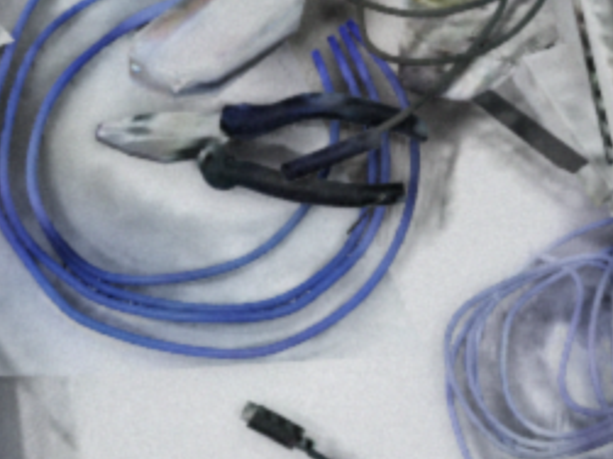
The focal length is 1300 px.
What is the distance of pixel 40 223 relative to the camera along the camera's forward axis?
636 millimetres

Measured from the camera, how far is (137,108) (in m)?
0.672

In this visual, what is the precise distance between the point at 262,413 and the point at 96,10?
236 mm

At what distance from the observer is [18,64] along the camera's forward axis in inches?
26.38

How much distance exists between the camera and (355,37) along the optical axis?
0.702 metres

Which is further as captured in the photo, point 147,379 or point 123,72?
point 123,72

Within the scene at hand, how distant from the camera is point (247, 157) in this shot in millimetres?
669

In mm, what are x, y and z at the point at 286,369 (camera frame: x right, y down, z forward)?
(-9, 68, 630)

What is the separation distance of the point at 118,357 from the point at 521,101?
10.02 inches

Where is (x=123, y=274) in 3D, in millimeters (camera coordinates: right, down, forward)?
(-89, 22, 630)

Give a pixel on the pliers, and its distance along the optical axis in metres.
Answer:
(252, 120), 0.656 metres

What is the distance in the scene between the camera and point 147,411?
2.020 feet

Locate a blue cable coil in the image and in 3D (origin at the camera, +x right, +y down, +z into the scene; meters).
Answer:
(186, 313), at (-0.057, 0.040, 0.625)

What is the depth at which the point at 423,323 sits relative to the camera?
0.646 metres

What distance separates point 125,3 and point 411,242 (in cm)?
20.0

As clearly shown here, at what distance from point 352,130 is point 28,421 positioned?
0.726ft

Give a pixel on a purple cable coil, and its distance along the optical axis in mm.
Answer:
[606, 428], 624 mm

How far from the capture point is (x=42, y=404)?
0.612 metres
